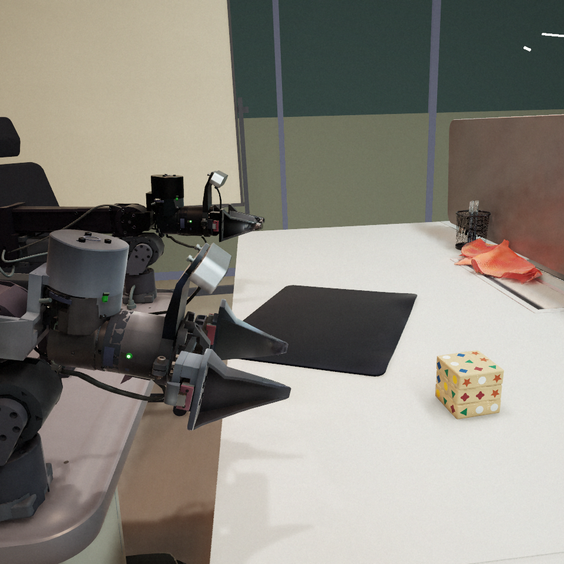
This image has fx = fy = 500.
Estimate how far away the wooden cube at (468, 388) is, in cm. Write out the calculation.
Real size ≈ 8.2 cm
Edge pixels: (468, 417), (470, 351)
Apparent size = sqrt((470 - 468)^2 + (417 - 351)^2) = 66 px
Distance = focal length * real size / apparent size = 500 * 8.2 / 66 = 62.1 cm
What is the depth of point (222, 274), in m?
0.404
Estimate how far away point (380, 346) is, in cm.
78.2
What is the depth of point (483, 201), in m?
1.394
